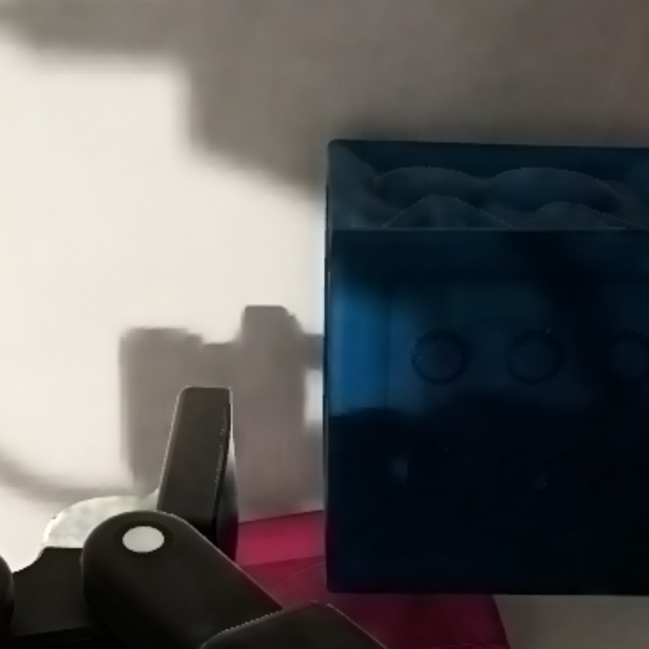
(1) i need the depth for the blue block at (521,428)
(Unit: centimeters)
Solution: 16.4 centimeters.
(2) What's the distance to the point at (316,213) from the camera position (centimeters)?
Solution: 20.3 centimeters.
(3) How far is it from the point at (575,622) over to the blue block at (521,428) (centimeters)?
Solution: 8.6 centimeters.
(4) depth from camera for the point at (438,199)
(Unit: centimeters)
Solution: 17.0 centimeters.
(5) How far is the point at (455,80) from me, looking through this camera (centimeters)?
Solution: 19.5 centimeters.
